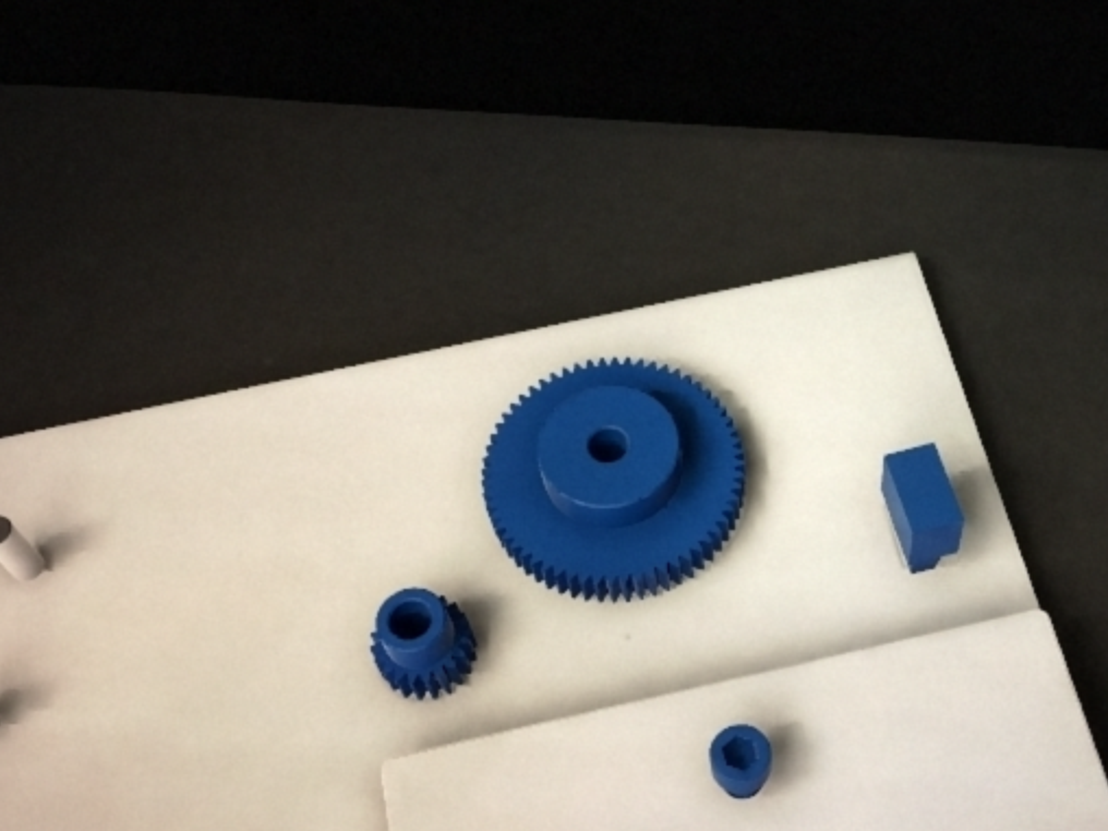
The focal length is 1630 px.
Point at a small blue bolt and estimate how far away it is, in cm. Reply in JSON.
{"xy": [747, 762], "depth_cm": 33.8}
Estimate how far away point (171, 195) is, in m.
0.45
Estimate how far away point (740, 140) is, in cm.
45.6
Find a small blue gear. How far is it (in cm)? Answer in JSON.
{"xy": [406, 651], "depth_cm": 35.5}
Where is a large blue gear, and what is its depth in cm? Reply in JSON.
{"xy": [622, 513], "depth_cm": 37.4}
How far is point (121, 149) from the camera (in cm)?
45.7
